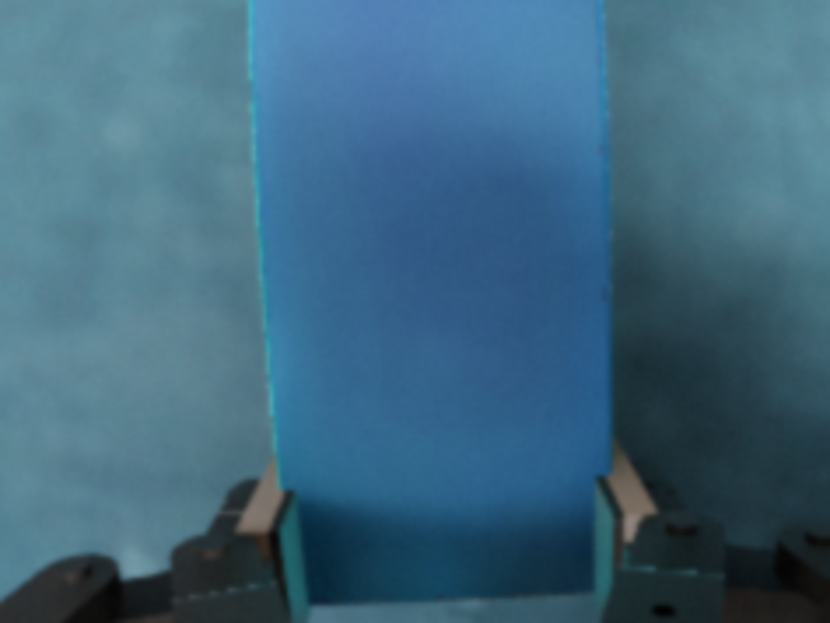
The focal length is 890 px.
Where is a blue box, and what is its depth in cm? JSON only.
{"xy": [471, 54], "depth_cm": 12.1}
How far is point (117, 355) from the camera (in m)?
0.220
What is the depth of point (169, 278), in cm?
21.6
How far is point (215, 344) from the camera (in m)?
0.220
